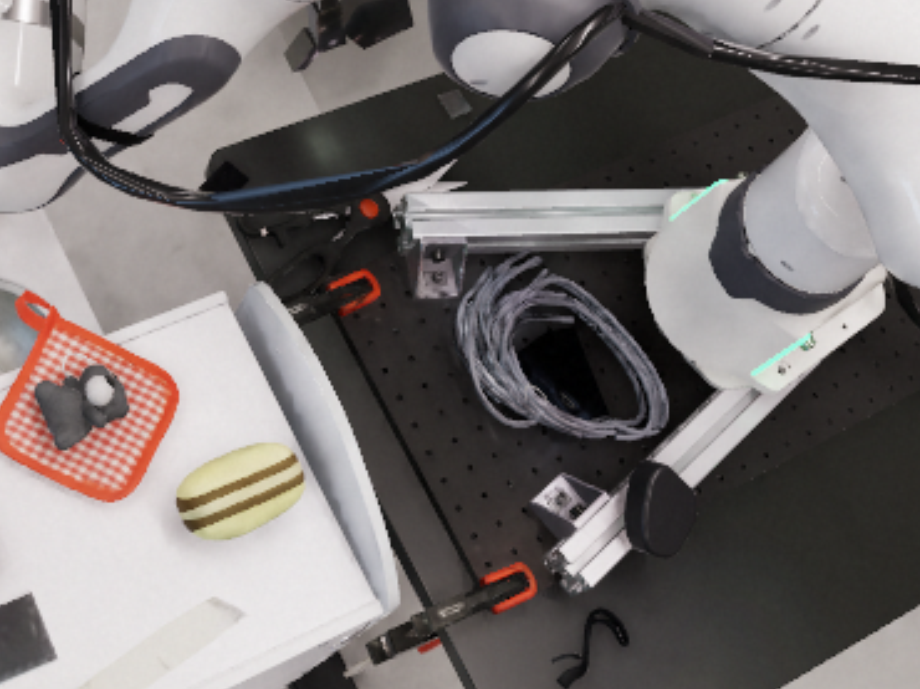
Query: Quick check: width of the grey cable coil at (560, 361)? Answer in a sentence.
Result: I'd put it at 0.18 m.
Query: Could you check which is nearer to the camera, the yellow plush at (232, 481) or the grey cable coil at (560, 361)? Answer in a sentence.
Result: The nearer one is the yellow plush.
